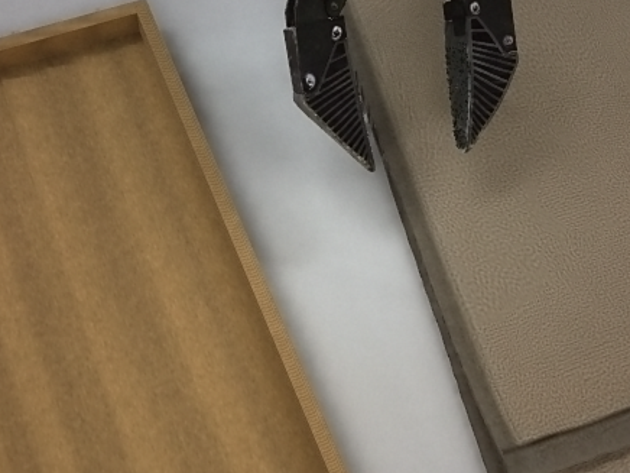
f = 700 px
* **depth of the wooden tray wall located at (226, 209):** 35.9 cm.
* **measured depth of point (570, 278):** 39.0 cm.
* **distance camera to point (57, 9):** 41.4 cm.
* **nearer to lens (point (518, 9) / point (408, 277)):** Point (408, 277).
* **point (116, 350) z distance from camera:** 34.5 cm.
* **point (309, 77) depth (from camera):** 32.8 cm.
